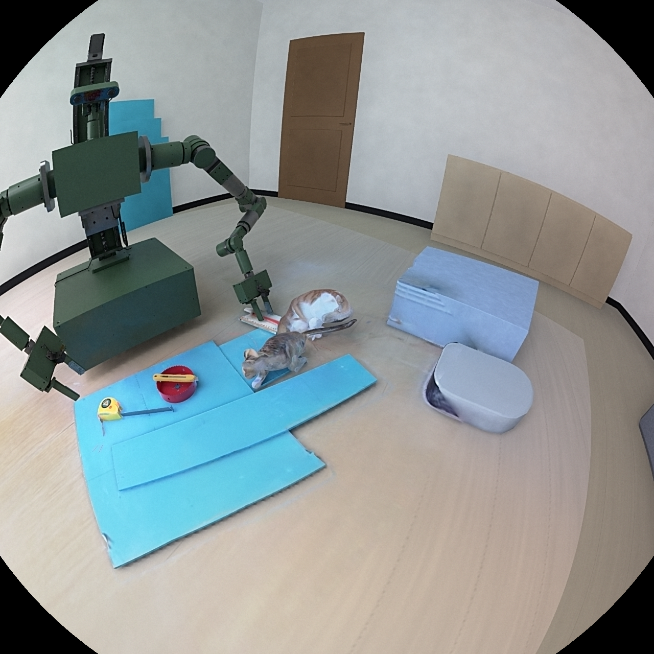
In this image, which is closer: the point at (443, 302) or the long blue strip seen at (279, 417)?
The long blue strip seen at (279, 417)
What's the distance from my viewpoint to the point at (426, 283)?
96.1 centimetres
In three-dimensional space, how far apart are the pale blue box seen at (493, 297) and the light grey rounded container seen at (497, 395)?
43.1 centimetres
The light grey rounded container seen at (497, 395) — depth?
69.2 centimetres
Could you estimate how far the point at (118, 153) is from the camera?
51.6 centimetres
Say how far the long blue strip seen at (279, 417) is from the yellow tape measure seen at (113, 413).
46.2 centimetres
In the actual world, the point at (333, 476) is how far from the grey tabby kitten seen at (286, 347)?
36.9 centimetres
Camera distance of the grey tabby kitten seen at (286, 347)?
76.4 centimetres
